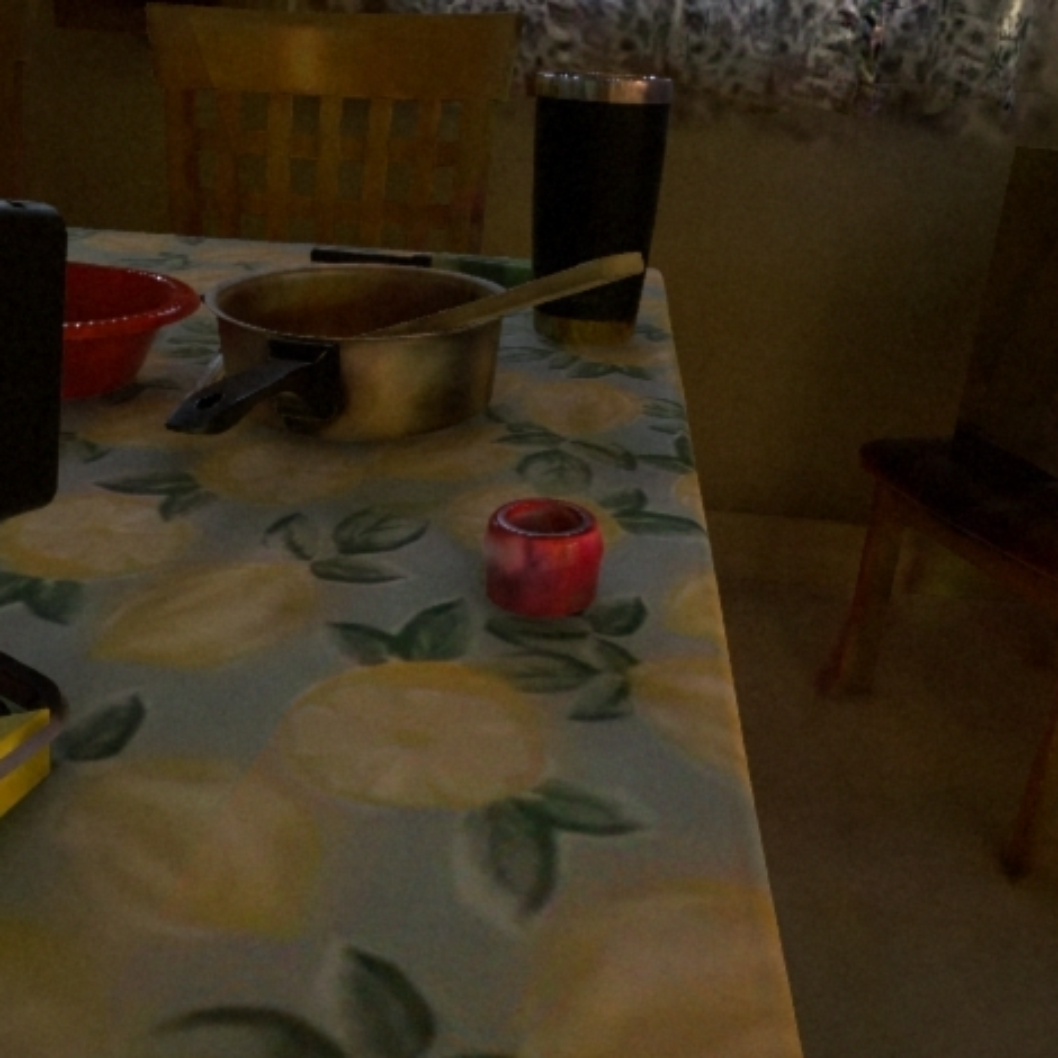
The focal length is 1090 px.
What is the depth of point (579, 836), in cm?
29.0
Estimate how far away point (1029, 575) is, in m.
1.337
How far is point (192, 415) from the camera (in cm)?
43.1
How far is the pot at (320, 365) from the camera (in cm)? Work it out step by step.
Real size: about 14.2 cm
Edges: (221, 347), (497, 357)
Size in pixels = sqrt((497 - 221)^2 + (357 - 347)^2) = 276 px
Depth = focal length * real size / size in pixels = 1090 * 14.2 / 276 = 56.1 cm
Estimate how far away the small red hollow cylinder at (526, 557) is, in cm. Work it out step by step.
Real size: about 4.3 cm
Edges: (483, 557), (603, 557)
Size in pixels = 603 - 483 = 120 px
Depth = focal length * real size / size in pixels = 1090 * 4.3 / 120 = 39.1 cm
